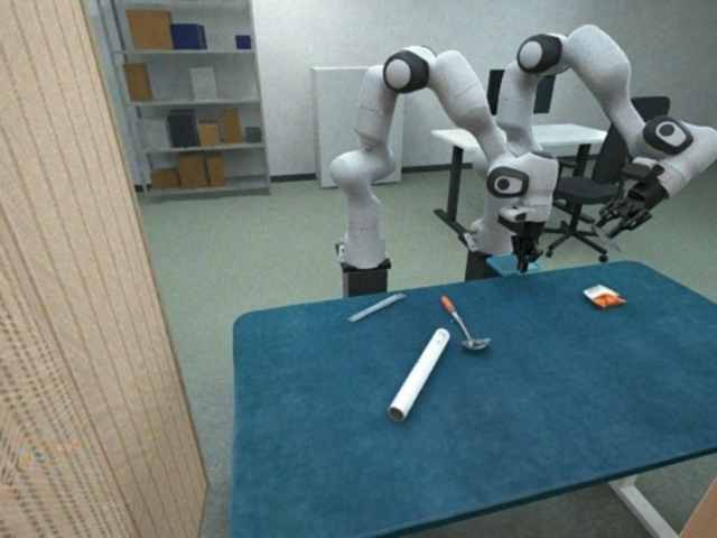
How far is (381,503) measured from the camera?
0.72 metres

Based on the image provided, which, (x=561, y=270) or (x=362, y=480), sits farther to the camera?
(x=561, y=270)

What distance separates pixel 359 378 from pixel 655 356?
742 mm

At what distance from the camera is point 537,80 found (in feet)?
4.21

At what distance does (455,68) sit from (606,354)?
2.661ft

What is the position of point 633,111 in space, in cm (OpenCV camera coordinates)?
(76.9, -44.0, 117.8)

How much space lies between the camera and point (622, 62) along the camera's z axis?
1091 mm

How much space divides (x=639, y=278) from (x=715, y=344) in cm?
35.2

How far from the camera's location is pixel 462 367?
40.16 inches

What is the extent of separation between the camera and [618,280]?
138.9cm

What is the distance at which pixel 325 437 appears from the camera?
838mm

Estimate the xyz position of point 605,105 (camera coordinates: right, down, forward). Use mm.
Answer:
(693, -457, 1182)

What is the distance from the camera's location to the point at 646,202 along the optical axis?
106.9cm

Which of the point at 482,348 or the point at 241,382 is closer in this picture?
the point at 241,382

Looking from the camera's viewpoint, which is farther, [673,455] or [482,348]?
[482,348]

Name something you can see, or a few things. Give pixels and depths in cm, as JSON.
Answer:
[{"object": "white roll", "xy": [424, 367], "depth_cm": 96.6}, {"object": "ladle", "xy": [477, 344], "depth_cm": 103.7}, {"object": "blue-rimmed panel", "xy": [500, 265], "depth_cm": 131.2}]

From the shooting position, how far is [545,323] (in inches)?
46.40

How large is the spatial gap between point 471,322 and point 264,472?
67.8 cm
